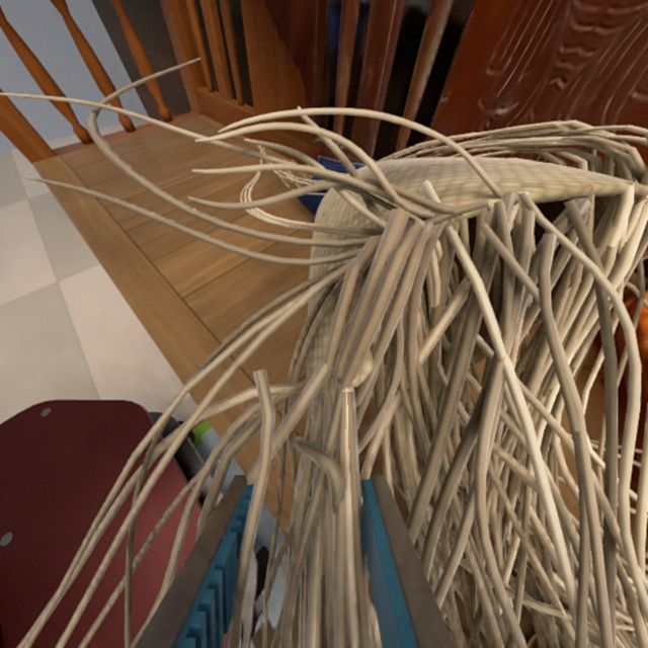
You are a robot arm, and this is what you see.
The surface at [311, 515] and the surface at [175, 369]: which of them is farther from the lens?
the surface at [175, 369]

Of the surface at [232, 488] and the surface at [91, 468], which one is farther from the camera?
the surface at [91, 468]

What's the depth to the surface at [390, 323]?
6.5cm

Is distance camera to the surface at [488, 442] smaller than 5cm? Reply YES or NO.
NO

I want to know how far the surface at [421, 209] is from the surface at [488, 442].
7.8cm

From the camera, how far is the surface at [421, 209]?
7.8cm

